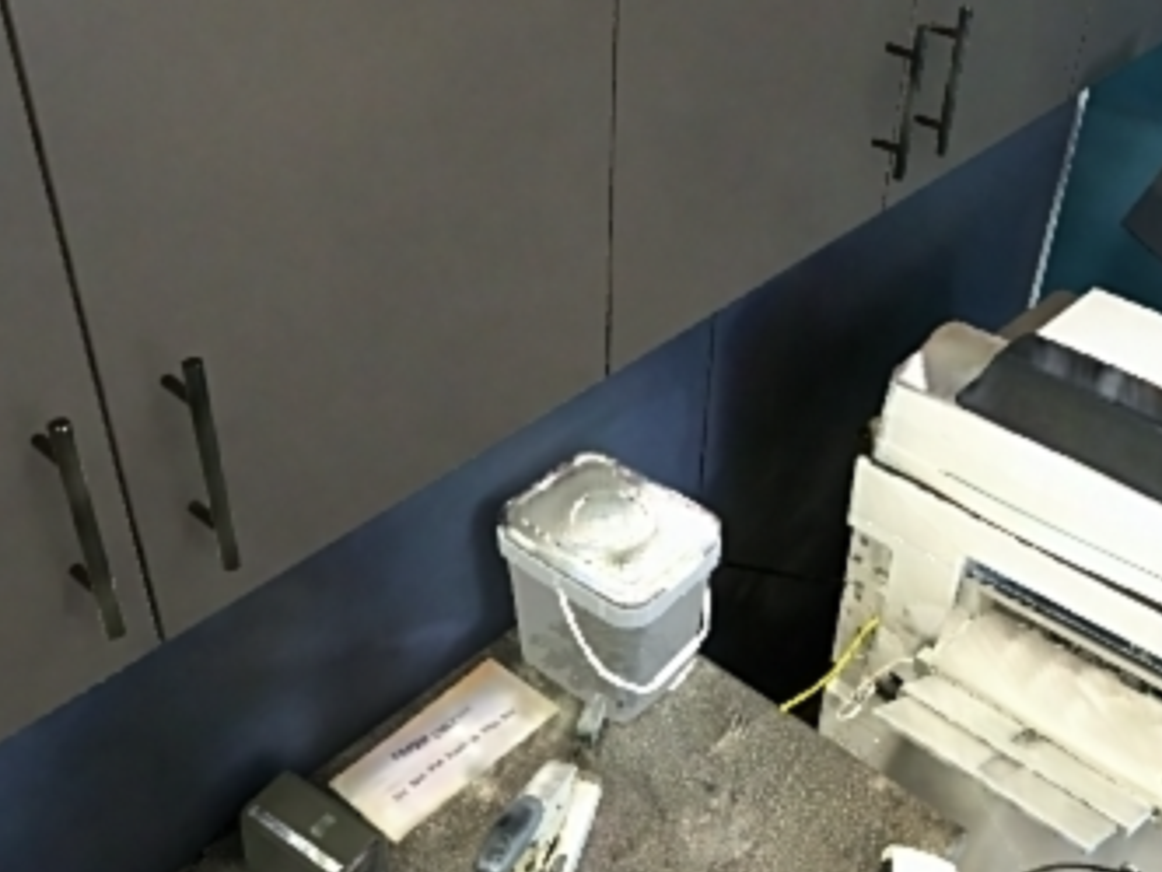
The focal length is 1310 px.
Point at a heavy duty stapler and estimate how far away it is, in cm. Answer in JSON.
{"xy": [537, 838], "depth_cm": 136.0}
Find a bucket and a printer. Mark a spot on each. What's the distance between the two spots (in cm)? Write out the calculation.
Bucket: pixel (593, 646), depth ≈ 159.7 cm
Printer: pixel (999, 782), depth ≈ 152.9 cm
Difference across the image ≈ 49.8 cm
Depth difference = 159.7 - 152.9 = 6.8 cm
Distance = √(difference across the image² + depth difference²) = √(49.8² + 6.8²) = 50.3 cm
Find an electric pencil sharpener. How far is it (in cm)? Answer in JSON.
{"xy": [306, 828], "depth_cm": 140.2}
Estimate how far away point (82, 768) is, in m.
1.290
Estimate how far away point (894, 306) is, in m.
2.302
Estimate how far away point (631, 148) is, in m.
1.020
